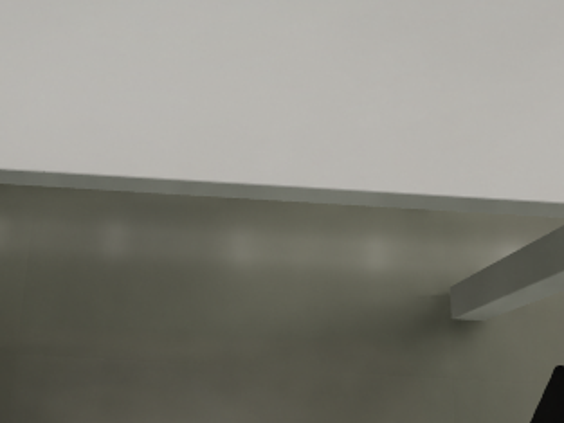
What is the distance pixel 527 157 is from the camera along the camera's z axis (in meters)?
0.429

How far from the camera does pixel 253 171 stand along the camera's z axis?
404mm

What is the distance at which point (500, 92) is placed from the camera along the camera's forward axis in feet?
1.440

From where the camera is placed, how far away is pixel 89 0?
0.421 metres

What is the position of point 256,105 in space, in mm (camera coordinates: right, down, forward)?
(-15, -60, 416)

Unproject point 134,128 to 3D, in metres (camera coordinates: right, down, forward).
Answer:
(-0.082, -0.046, 0.402)

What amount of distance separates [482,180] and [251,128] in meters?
0.128

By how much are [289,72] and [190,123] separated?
2.55 inches

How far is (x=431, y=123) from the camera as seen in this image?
0.427 m

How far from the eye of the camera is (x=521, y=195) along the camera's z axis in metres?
0.422

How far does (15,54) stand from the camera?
1.327 ft

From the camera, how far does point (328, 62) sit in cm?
43.0

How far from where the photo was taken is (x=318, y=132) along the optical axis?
0.416 meters

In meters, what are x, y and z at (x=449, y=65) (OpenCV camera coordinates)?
(0.094, -0.084, 0.440)
